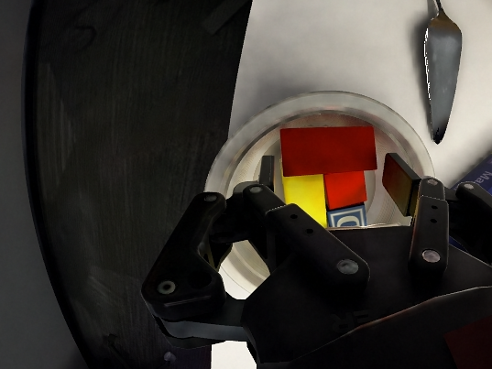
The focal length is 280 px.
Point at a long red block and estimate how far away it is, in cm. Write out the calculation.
Location: (295, 159)
Opposite edges: (281, 152), (375, 146)
Size in the image = √((375 - 281)² + (152 - 146)²) = 94 px
Real size ≈ 5.7 cm
Distance from the camera = focal length · real size / size in the image = 280 · 5.7 / 94 = 17.0 cm
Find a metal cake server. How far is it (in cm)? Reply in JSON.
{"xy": [442, 90], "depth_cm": 20.6}
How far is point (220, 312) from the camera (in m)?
0.070
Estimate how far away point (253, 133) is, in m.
0.155
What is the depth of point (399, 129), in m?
0.158
